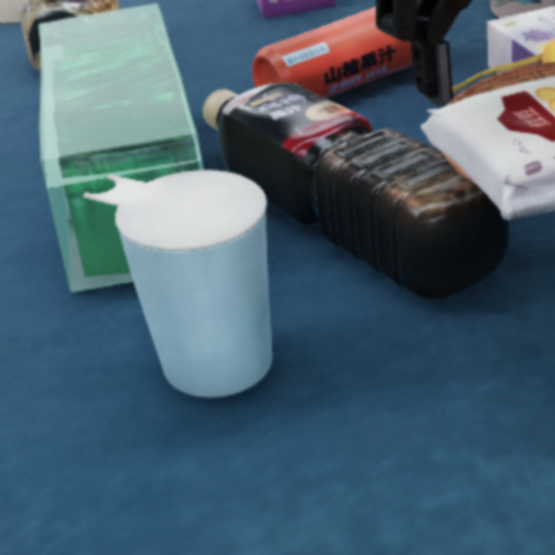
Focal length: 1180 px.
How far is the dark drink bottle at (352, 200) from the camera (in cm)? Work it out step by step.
True size ≈ 7.9 cm
Edge pixels: (328, 239), (395, 131)
Apparent size = √((395 − 328)² + (239 − 131)²) = 127 px
Distance = focal length × true size ÷ apparent size = 1180 × 7.9 ÷ 127 = 73.4 cm
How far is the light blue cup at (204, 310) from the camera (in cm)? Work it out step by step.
True size ≈ 6.6 cm
Edge pixels: (145, 319), (268, 301)
Apparent size = √((268 − 145)² + (319 − 301)²) = 124 px
Distance = focal length × true size ÷ apparent size = 1180 × 6.6 ÷ 124 = 62.8 cm
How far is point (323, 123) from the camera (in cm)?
76.6
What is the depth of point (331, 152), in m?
0.73
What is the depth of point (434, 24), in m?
0.65
